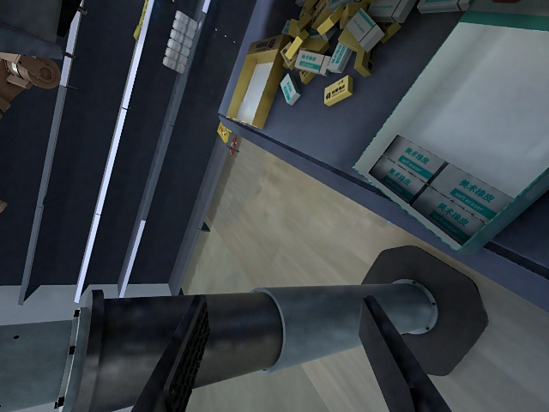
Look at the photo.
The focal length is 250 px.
Prompt: Which of the boxed white eraser near (425,172) and the yellow display box near (259,96) sits nearer to my fingertips? Answer in a sentence.
Response: The boxed white eraser, it's closer.

Prompt: How far should I advance the hand so its fingertips are level with the white eraser near (365,38)? A rough figure will do. Answer in a sentence.
Response: That'd be 0.19 m.

Prompt: Please tell me how far I should go up or down in the end effector's frame to center on the white eraser near (365,38). A rough figure will do. Tell me briefly.
Response: 0.19 m up in the wrist view.

Prompt: From fingertips to the yellow eraser near (303,38), what's the distance? A rough figure will do. Answer in a sentence.
Response: The gap is 0.37 m.

Prompt: Teleop check: in the wrist view, should I jog up or down to line up with point (546,51), and how far? A rough figure will do. Answer in a sentence.
Response: It's 0.15 m up.

Prompt: Are my fingertips within 0.1 m of point (312,119)?
Response: no

Prompt: The gripper needs to line up with the white eraser near (365,38); what side-to-side move does that take? A rough figure will do. Tell me briefly.
Response: Close to 0.09 m to the right.

Prompt: Operator question: is point (123,386) on the right of the gripper?
Response: no

